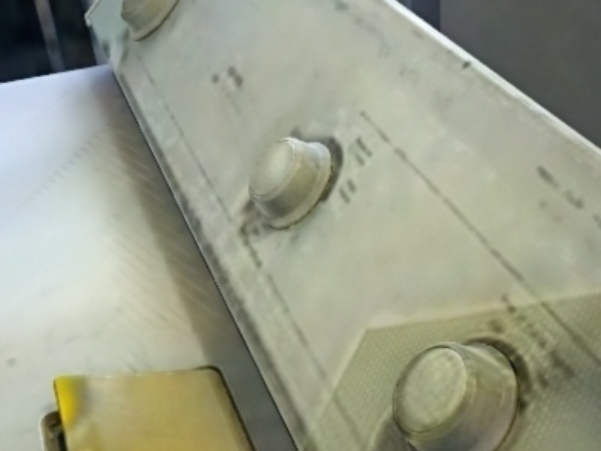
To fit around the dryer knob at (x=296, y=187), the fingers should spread 4.6 centimeters.
